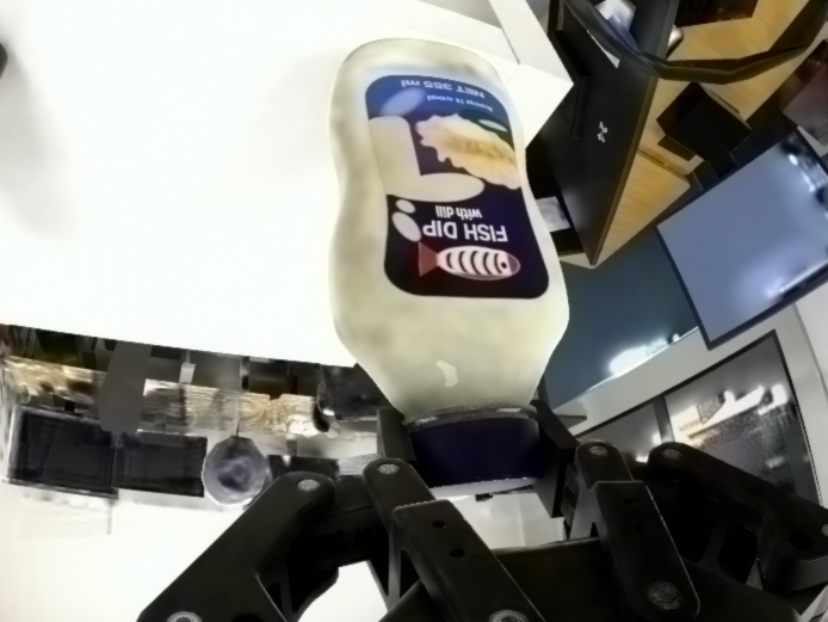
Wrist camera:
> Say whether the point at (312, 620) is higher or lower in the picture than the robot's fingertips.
lower
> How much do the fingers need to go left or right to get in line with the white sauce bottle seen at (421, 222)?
14 mm to the left
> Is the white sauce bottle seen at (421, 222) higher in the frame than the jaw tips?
yes
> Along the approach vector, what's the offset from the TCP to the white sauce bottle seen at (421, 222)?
7 mm
